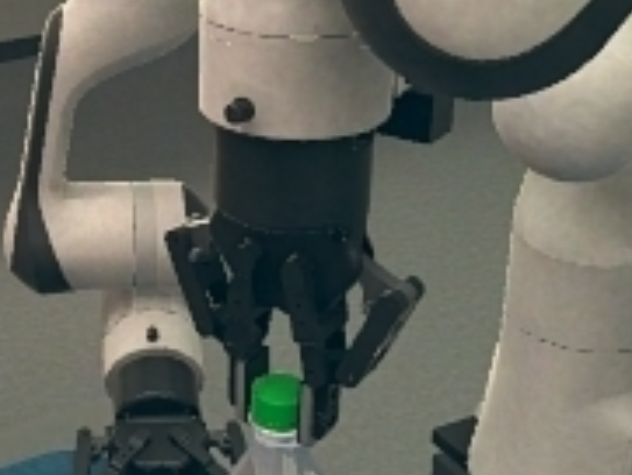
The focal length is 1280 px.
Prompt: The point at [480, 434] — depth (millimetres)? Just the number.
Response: 1030

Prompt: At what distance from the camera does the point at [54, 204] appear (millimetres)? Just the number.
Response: 1072

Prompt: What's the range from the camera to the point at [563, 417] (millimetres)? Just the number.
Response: 958

